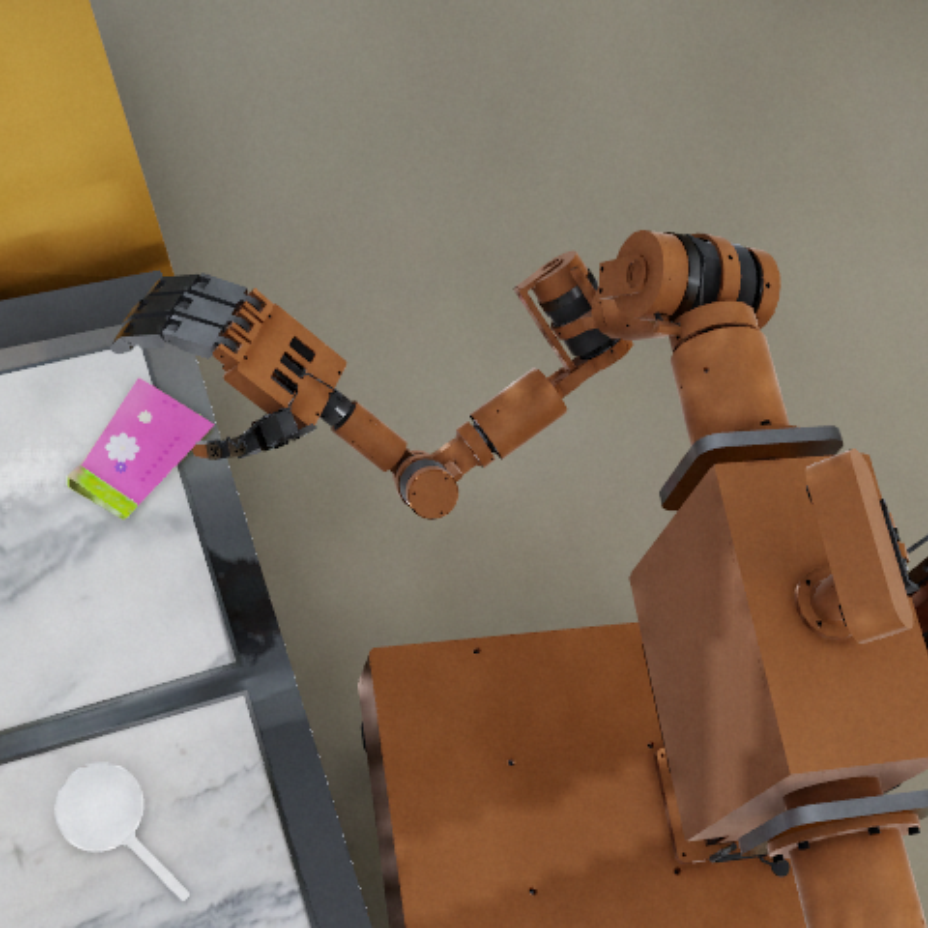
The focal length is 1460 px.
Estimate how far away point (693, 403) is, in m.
1.487
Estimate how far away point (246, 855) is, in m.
1.987
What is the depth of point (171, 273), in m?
2.417
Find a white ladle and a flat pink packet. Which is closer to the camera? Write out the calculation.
White ladle: at (99, 816), depth ≈ 197.1 cm
Flat pink packet: at (113, 463), depth ≈ 219.1 cm
Depths: 197.1 < 219.1
Closer: white ladle
